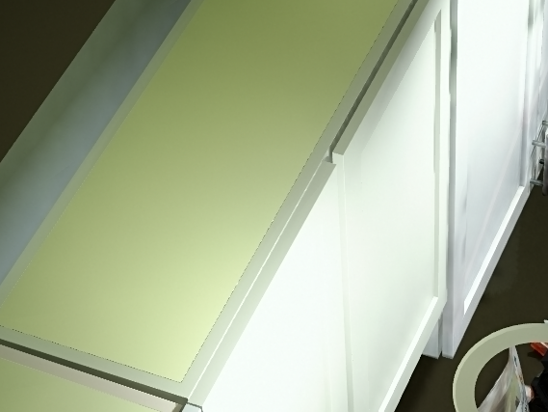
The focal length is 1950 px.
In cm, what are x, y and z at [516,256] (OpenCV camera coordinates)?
(52.0, 10.7, 417.0)

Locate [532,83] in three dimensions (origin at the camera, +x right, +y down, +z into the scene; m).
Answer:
(0.457, -0.217, 3.449)

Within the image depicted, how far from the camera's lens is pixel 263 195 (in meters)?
2.481

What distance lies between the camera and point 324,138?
254.2 cm

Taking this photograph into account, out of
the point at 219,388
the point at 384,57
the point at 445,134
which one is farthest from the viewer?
the point at 445,134

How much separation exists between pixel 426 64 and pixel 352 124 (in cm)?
30.4

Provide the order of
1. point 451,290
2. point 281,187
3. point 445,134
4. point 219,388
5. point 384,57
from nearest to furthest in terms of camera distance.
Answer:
point 219,388, point 281,187, point 384,57, point 445,134, point 451,290

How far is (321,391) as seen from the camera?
2777 mm

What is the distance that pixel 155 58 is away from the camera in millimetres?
2664

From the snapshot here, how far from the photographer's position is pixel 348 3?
271.5 cm

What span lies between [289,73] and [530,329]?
0.655 m

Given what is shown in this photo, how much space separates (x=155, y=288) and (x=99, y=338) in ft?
0.320

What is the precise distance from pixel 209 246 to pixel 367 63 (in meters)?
0.378

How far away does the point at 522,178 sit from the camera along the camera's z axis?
11.877 ft

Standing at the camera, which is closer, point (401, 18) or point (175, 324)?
point (175, 324)

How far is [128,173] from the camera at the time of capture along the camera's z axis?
2.522 metres

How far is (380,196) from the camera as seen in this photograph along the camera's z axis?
277.8 cm

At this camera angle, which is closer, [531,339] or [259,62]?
[531,339]

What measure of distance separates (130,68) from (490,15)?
28.25 inches

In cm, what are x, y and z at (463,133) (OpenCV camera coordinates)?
(29.9, -11.4, 307.0)

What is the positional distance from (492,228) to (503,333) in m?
1.415

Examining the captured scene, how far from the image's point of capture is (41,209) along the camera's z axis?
8.085 ft

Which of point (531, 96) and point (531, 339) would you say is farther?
point (531, 96)
